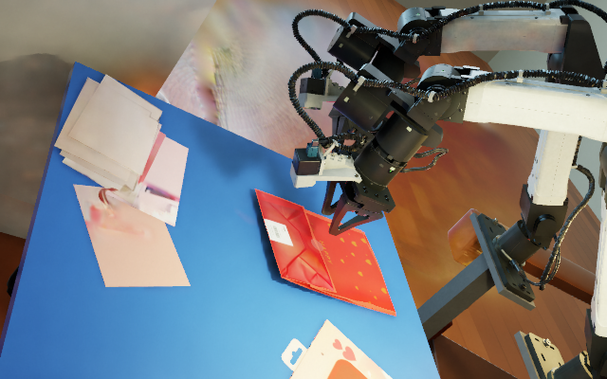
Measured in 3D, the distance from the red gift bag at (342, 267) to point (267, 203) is 0.15 meters.
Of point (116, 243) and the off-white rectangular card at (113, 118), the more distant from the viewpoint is the off-white rectangular card at (113, 118).
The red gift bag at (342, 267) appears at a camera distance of 0.98 meters.
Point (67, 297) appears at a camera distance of 0.64 meters.
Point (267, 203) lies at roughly 0.97 meters from the camera.
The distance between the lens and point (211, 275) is 0.80 meters.
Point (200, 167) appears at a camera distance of 0.95 meters.
